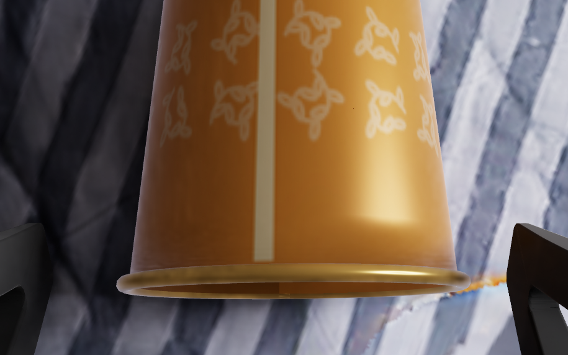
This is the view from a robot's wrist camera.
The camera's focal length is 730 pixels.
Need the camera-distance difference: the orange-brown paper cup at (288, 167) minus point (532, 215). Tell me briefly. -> -7.3 cm, approximately.
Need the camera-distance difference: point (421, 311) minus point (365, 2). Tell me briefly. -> 5.4 cm, approximately.
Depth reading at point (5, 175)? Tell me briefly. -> Somewhere near 18.1 cm.
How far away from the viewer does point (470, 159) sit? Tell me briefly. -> I'd say 19.7 cm.
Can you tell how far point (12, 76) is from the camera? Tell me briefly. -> 18.3 cm or so.
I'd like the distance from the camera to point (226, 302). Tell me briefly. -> Roughly 18.5 cm from the viewpoint.
